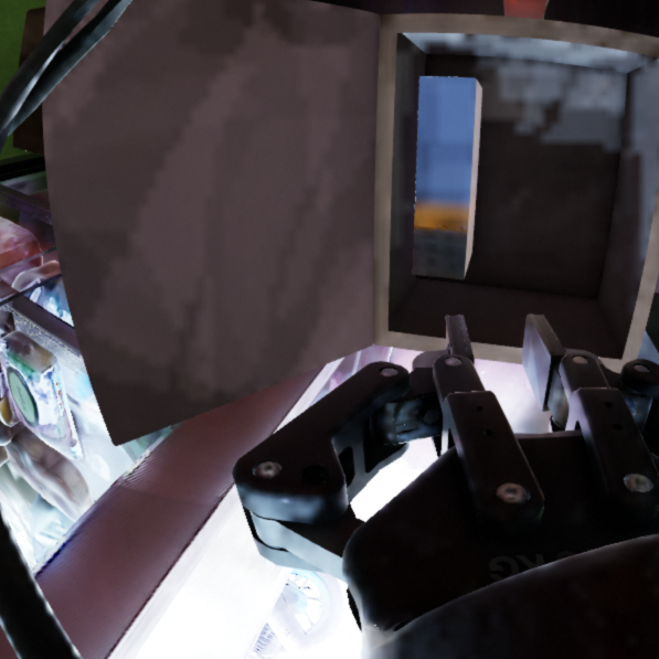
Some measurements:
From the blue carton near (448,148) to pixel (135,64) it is 243 mm.
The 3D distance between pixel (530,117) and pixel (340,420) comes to 385 mm.
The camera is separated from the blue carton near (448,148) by 322 mm.
